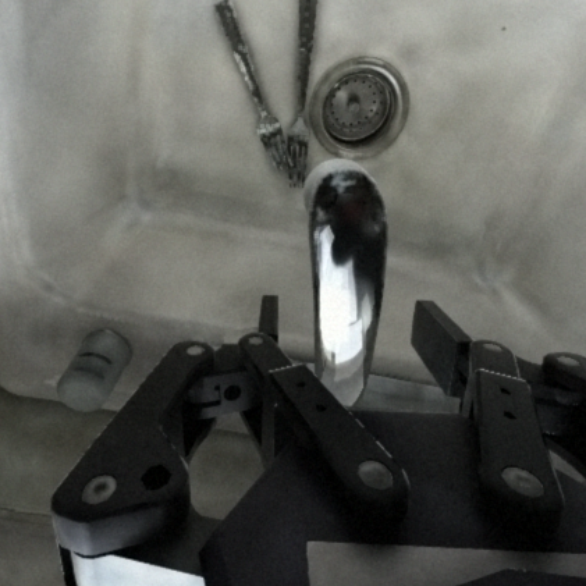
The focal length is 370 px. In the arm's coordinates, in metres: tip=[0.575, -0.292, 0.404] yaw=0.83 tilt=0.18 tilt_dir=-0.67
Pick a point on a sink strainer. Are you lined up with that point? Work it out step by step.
Sink strainer: at (350, 113)
Spot straight below the gripper: (299, 163)
Gap right in the image ≈ 0.064 m
Gap up in the image ≈ 0.054 m
Image right, in the arm's axes = (cos(yaw), sin(yaw)) = (cos(0.83), sin(0.83)) = (0.675, 0.738)
Image up, in the arm's axes = (-sin(yaw), cos(yaw)) = (-0.738, 0.675)
Move = gap right × image right + gap up × image up = 0.064 × (0.675, 0.738) + 0.054 × (-0.738, 0.675) = (0.003, 0.084) m
Goal = tip + move = (0.575, -0.292) + (0.003, 0.084) = (0.578, -0.208) m
Distance to move = √(0.003² + 0.084²) = 0.084 m
Lined up (within 0.02 m)? 0.084 ≥ 0.02, so no
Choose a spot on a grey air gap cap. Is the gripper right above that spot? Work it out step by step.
Grey air gap cap: at (105, 351)
Spot straight below the gripper: (299, 163)
Gap right in the image ≈ -0.170 m
Gap up in the image ≈ -0.112 m
Image right, in the arm's axes = (cos(yaw), sin(yaw)) = (cos(0.83), sin(0.83)) = (0.675, 0.738)
Image up, in the arm's axes = (-sin(yaw), cos(yaw)) = (-0.738, 0.675)
Move = gap right × image right + gap up × image up = -0.170 × (0.675, 0.738) + (-0.112) × (-0.738, 0.675) = (-0.032, -0.201) m
Goal = tip + move = (0.575, -0.292) + (-0.032, -0.201) = (0.543, -0.493) m
Distance to move = √((-0.032)² + (-0.201)²) = 0.204 m
Lined up (within 0.02 m)? 0.204 ≥ 0.02, so no
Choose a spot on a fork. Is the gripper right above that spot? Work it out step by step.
Fork: at (267, 127)
Spot straight below the gripper: (299, 163)
Gap right in the image ≈ -0.039 m
Gap up in the image ≈ 0.041 m
Image right, in the arm's axes = (cos(yaw), sin(yaw)) = (cos(0.83), sin(0.83)) = (0.675, 0.738)
Image up, in the arm's axes = (-sin(yaw), cos(yaw)) = (-0.738, 0.675)
Move = gap right × image right + gap up × image up = -0.039 × (0.675, 0.738) + 0.041 × (-0.738, 0.675) = (-0.057, -0.001) m
Goal = tip + move = (0.575, -0.292) + (-0.057, -0.001) = (0.518, -0.293) m
Distance to move = √((-0.057)² + (-0.001)²) = 0.057 m
Lined up (within 0.02 m)? 0.057 ≥ 0.02, so no
